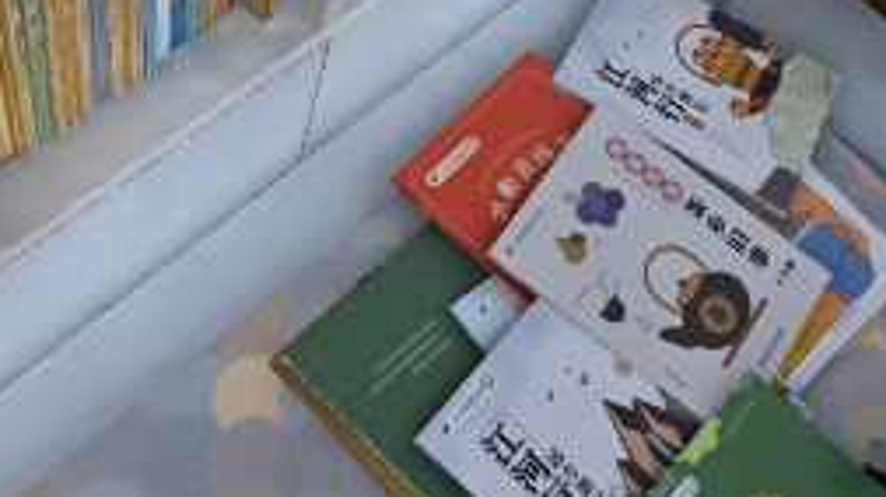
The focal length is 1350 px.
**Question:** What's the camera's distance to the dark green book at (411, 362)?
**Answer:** Approximately 37.6 inches.

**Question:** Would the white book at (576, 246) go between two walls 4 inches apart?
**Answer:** No.

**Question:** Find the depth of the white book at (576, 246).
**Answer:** Approximately 39.2 inches.

